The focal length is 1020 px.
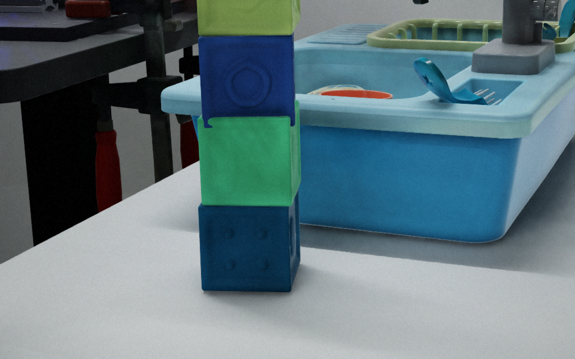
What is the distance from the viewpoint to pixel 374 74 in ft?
2.915

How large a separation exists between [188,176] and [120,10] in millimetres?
173

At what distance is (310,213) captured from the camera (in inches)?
28.51

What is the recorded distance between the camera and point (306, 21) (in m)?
1.650

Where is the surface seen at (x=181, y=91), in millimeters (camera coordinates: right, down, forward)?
(-76, -62, 722)

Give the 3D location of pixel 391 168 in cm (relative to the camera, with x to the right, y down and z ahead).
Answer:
(7.0, -0.8, 68.0)

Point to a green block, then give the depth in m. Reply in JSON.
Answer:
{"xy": [269, 174], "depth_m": 0.592}

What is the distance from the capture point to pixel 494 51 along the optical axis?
0.763m

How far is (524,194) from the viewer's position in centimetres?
73.6

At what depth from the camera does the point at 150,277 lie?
64.1 centimetres

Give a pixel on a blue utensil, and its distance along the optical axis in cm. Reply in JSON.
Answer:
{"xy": [438, 88], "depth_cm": 65.0}

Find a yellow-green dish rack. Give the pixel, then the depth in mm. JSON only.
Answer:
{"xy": [395, 43], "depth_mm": 883}

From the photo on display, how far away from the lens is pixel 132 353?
53.5 cm

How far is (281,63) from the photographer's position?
578 mm

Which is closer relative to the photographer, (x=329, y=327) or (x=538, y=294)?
(x=329, y=327)

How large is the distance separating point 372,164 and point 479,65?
137mm

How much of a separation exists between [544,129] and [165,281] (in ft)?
1.018

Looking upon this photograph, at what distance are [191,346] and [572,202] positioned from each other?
356 mm

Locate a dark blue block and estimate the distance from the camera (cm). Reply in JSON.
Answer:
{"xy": [242, 253], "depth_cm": 60.7}

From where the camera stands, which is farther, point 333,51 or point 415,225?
point 333,51

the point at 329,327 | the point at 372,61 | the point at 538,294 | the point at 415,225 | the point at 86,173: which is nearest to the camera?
the point at 329,327
